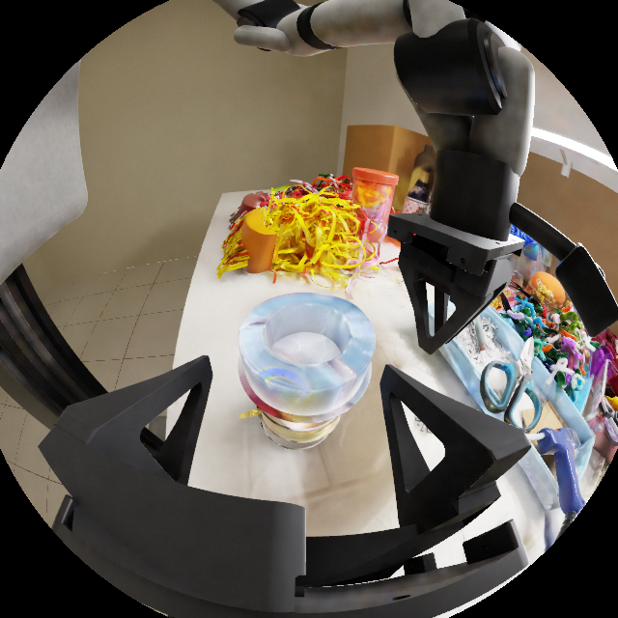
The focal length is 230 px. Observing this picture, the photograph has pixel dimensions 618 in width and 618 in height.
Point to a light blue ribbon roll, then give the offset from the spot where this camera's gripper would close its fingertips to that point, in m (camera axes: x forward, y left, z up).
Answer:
(307,359), offset (0.036, -0.005, -0.002)

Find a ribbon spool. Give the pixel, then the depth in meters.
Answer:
(296, 436), 0.148 meters

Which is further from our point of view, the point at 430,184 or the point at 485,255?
the point at 430,184

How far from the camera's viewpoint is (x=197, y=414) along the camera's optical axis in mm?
92

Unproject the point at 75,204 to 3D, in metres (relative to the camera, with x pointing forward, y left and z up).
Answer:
(0.120, 0.212, 0.095)

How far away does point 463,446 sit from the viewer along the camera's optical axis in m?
0.046

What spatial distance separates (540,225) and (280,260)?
0.356 m

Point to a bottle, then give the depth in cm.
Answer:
[419, 188], 60.7 cm

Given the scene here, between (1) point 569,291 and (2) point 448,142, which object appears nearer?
(1) point 569,291

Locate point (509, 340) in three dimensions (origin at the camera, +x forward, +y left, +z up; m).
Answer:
(0.265, -0.309, -0.048)

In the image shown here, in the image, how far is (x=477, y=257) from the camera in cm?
8.3

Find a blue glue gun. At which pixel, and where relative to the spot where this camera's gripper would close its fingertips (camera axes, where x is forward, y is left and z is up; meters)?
(539, 437), offset (0.014, -0.241, -0.100)

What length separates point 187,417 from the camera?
8.8 cm

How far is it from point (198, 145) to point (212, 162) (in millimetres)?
197

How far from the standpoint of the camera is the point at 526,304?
0.886 ft

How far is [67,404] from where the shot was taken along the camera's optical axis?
16.7 cm

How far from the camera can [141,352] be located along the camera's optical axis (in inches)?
42.67

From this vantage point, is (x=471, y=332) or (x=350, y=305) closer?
(x=350, y=305)

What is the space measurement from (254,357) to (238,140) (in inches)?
76.08

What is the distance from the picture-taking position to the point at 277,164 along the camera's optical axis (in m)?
1.634

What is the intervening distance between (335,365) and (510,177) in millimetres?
142
